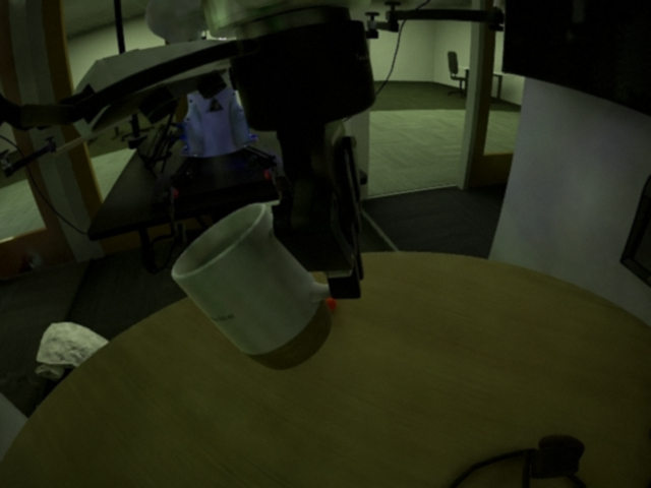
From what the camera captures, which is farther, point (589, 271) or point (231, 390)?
point (589, 271)

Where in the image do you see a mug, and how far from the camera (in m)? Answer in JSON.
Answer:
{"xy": [261, 291], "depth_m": 0.214}

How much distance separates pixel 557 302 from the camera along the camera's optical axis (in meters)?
0.37

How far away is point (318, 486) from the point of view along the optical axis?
0.714ft

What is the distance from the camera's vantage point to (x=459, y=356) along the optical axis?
1.057ft

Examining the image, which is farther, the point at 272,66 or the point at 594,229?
the point at 594,229

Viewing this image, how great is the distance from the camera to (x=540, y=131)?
649mm

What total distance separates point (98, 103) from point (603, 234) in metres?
0.81

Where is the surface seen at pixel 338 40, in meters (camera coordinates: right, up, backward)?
(0.006, 0.091, -0.128)

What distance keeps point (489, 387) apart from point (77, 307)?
6.171 feet

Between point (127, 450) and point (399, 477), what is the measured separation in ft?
0.81

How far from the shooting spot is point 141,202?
63.1 centimetres

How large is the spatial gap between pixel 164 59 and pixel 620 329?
0.56 metres

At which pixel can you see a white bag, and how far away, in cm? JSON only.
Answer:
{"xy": [69, 340], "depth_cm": 106.6}

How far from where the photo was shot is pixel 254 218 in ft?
0.86

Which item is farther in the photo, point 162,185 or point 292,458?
point 162,185

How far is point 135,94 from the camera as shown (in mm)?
127

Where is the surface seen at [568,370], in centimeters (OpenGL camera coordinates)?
(27.4, -14.3, -28.3)

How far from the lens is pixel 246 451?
243mm
